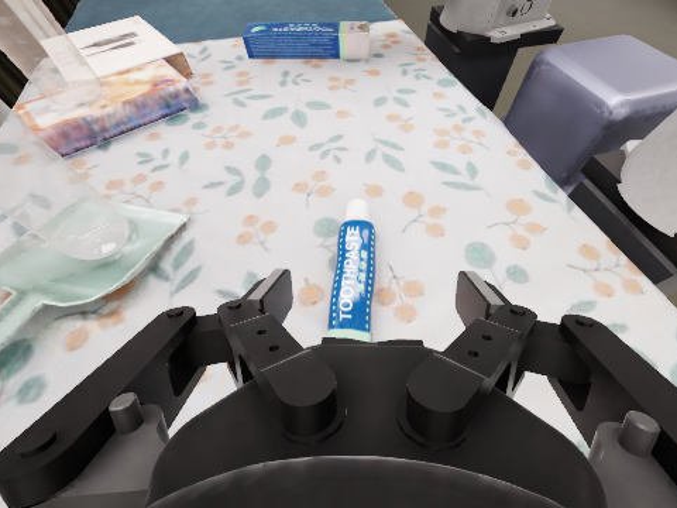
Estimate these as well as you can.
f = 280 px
The image puts the spot at pixel <535, 426> at a depth of 5.4 centimeters.
Looking through the camera, the clear bottle located at <4, 157> is about 21.2 centimeters away.
Measured from the camera, the spot at pixel <150, 418> is 7.1 centimeters away.
Out of the blue toothpaste box located at <330, 44> and the green dustpan located at <26, 270>, closest to the camera is the green dustpan.
Looking at the blue toothpaste tube located at <349, 306> and the spot at pixel <559, 57>, the camera sits closer to the blue toothpaste tube located at <349, 306>.
Comparing the spot at pixel <74, 131> and the spot at pixel <528, 31>, the more distant object is the spot at pixel <528, 31>.
In the comparison between the spot at pixel <279, 369> and the spot at pixel <140, 24>, the closer to the camera is the spot at pixel <279, 369>.
